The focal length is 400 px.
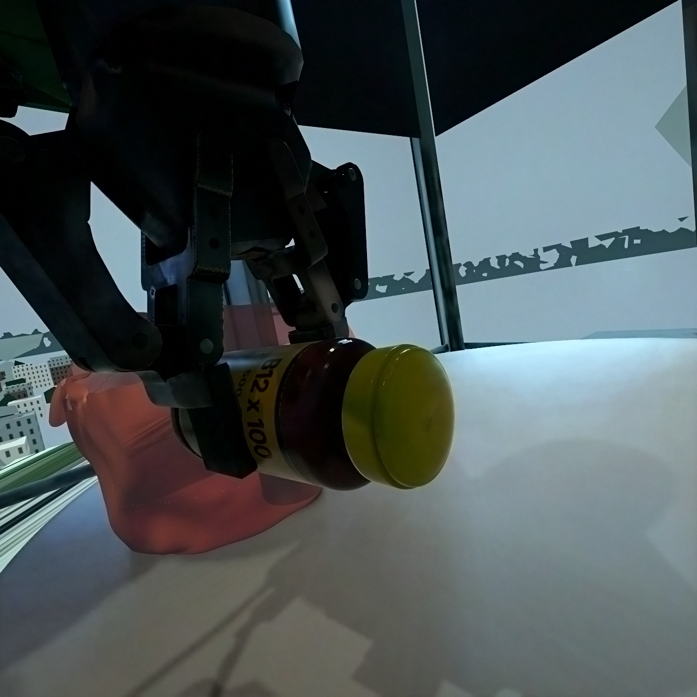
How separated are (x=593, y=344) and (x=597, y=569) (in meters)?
0.604

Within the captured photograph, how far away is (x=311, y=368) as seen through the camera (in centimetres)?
11.3

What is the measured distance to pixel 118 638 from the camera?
22.4 cm

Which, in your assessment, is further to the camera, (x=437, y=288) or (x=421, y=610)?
(x=437, y=288)

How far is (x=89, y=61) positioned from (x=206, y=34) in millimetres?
30

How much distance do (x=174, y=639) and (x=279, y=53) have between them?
275 mm

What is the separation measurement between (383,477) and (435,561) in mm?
171

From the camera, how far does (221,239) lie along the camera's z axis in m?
0.116

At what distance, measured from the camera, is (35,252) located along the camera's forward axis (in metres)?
0.085

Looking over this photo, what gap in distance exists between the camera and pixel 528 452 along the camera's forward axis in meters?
0.352

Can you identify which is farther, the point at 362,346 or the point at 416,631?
the point at 416,631

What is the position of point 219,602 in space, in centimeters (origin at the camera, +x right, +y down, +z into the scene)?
(-7.7, 15.2, 23.7)

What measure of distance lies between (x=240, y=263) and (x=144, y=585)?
3.304 ft

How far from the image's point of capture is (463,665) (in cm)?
17.0

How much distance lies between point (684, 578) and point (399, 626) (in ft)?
0.461

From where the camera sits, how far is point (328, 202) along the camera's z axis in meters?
0.174

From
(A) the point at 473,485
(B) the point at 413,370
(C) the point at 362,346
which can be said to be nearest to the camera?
(B) the point at 413,370

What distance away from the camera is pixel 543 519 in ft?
0.843

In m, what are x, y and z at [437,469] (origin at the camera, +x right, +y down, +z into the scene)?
(0.025, 0.034, 0.112)

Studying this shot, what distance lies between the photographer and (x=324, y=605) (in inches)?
8.64

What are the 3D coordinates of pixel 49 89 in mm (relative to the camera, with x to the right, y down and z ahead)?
(-127, -110, 168)

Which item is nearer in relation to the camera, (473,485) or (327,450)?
(327,450)

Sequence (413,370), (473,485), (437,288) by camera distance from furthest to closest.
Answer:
(437,288) → (473,485) → (413,370)
